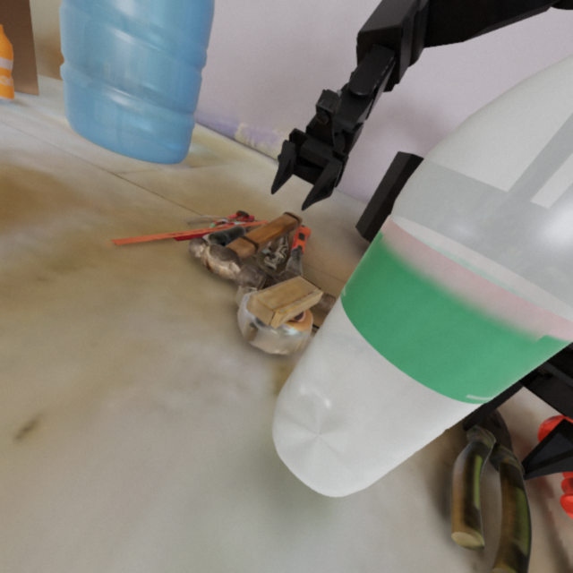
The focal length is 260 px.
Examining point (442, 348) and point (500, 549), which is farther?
point (500, 549)

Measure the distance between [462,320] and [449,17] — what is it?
2.551ft

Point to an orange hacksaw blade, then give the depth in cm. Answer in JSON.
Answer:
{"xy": [119, 242], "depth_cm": 31.2}

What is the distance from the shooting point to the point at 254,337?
25.0cm

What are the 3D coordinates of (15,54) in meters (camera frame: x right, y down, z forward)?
(-0.658, -0.564, 0.622)

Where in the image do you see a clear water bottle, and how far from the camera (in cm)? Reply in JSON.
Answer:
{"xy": [468, 267], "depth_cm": 8.2}

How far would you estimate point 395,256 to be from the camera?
0.331 ft

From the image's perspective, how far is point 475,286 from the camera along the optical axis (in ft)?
0.27

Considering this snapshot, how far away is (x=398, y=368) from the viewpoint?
103mm

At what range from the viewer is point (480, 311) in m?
0.08

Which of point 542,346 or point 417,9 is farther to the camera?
point 417,9

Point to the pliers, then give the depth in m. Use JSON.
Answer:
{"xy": [500, 453], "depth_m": 0.249}

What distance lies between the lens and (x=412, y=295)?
95mm

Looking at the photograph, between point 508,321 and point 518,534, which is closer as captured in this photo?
point 508,321

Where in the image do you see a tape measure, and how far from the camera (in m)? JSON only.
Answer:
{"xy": [258, 332], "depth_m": 0.246}

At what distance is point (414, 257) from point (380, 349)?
0.130ft

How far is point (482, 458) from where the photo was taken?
0.760 feet

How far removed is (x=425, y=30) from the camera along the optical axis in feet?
1.85

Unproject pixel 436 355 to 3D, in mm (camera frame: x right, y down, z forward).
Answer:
(55, 26, 94)

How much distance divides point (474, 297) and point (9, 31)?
1056mm

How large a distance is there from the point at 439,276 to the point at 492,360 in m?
0.04

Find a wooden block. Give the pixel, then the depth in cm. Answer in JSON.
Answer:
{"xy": [263, 300], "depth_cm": 23.9}
